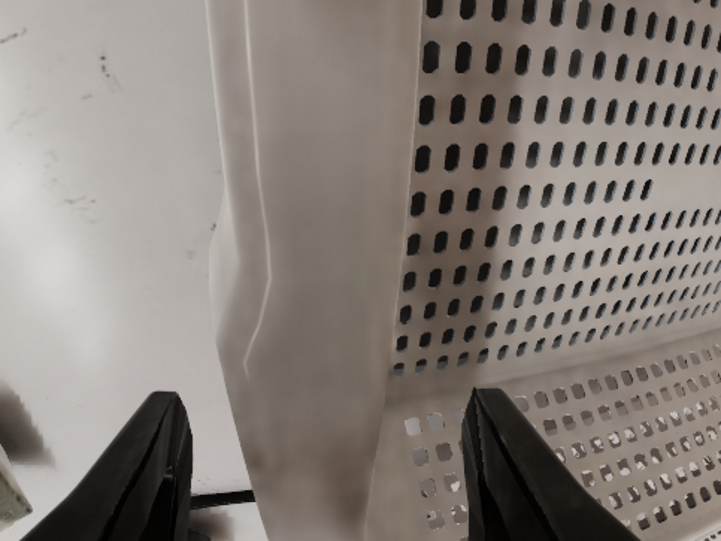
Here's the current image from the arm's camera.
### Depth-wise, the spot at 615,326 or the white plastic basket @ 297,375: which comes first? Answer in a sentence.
Between the spot at 615,326 and the white plastic basket @ 297,375, the one that comes first in depth is the white plastic basket @ 297,375.

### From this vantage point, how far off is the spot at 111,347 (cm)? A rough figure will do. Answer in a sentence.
Seen from the camera, the spot at 111,347 lies at a depth of 18 centimetres.

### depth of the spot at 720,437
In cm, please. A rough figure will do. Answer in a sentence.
Looking through the camera, the spot at 720,437 is about 21 centimetres away.

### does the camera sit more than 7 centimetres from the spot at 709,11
yes

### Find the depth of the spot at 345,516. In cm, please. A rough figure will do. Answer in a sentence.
The picture puts the spot at 345,516 at a depth of 7 centimetres.

